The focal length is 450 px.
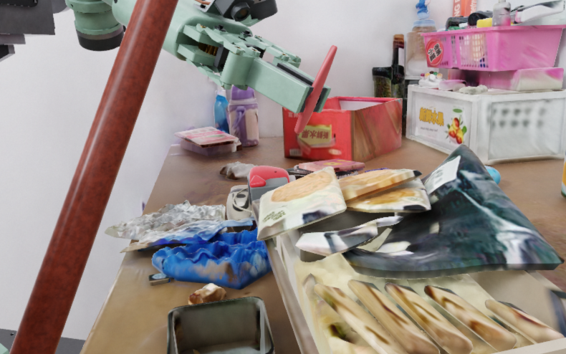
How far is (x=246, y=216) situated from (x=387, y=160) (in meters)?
0.509

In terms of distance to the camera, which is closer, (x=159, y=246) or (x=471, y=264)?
(x=471, y=264)

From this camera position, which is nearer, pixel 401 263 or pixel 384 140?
pixel 401 263

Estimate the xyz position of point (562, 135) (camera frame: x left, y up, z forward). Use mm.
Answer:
(-609, 90, 989)

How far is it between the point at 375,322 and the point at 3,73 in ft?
4.177

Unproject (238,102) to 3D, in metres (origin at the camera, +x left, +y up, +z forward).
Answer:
(0.120, 0.203, 1.220)

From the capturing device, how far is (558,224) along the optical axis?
654mm

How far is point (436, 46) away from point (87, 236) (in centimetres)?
110.8

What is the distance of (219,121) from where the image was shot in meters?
1.299

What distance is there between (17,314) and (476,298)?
145.0 cm

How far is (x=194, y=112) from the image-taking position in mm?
1326

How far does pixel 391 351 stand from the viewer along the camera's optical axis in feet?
0.918

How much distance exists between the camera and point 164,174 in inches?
39.70

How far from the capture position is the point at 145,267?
57.2 centimetres

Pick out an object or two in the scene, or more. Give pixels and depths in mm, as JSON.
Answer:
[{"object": "biscuit packet", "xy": [286, 200], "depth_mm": 460}, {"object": "black plastic bag", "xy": [485, 228], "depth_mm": 384}, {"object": "flat tapered red stick", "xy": [324, 67], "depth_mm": 341}]

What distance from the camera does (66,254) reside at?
242 mm

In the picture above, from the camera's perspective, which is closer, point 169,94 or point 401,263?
point 401,263

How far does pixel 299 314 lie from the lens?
30.7cm
